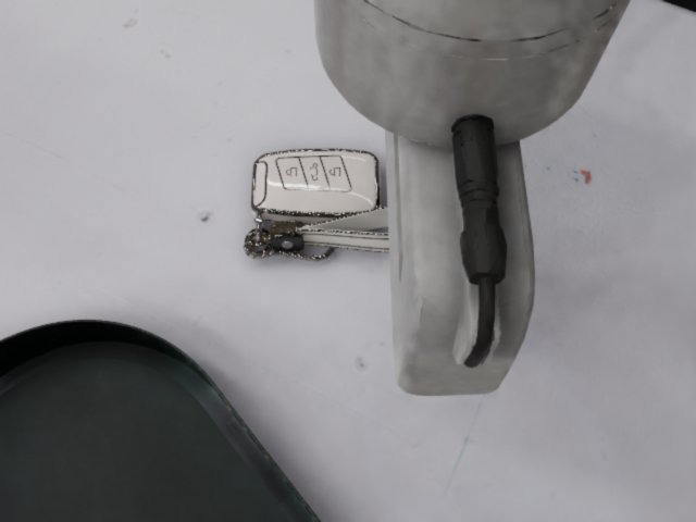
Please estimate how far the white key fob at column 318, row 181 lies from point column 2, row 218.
6.7 in
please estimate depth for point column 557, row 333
13.6 in
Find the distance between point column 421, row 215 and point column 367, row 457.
6.5 in
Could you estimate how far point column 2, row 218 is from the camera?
14.5 in
